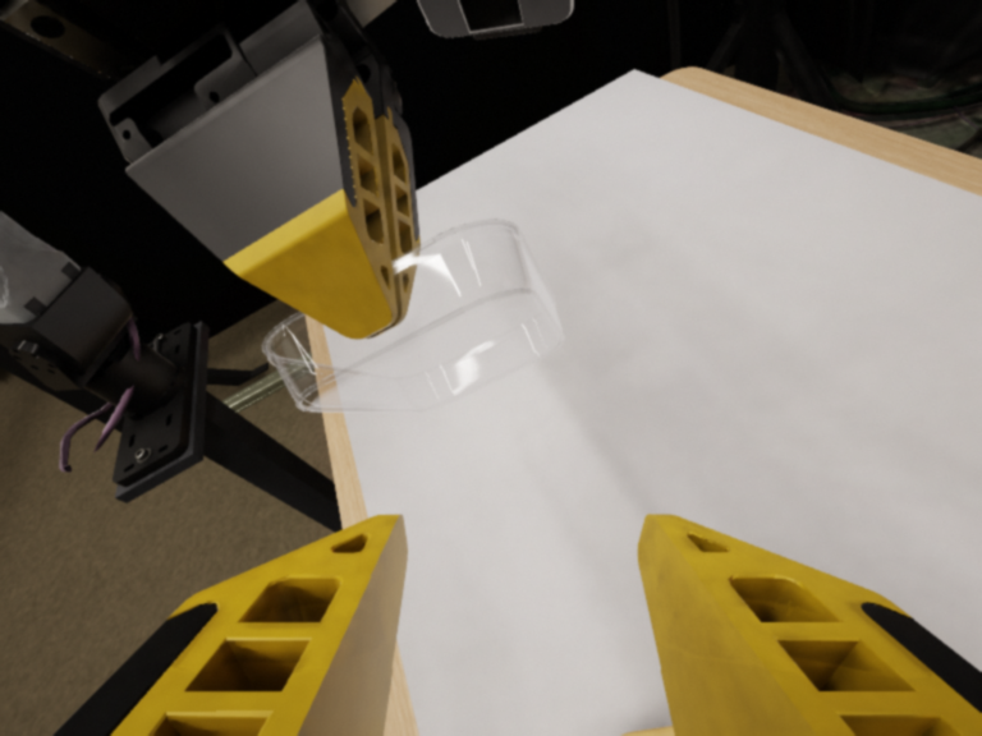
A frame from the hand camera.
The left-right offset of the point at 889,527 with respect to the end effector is 197 millimeters right.
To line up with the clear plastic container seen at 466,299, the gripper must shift left.
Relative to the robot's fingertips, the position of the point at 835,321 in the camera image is higher.
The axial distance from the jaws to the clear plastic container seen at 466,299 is 58 millimeters.
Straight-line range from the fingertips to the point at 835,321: 322 millimeters.
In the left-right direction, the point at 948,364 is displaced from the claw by 263 millimeters right.
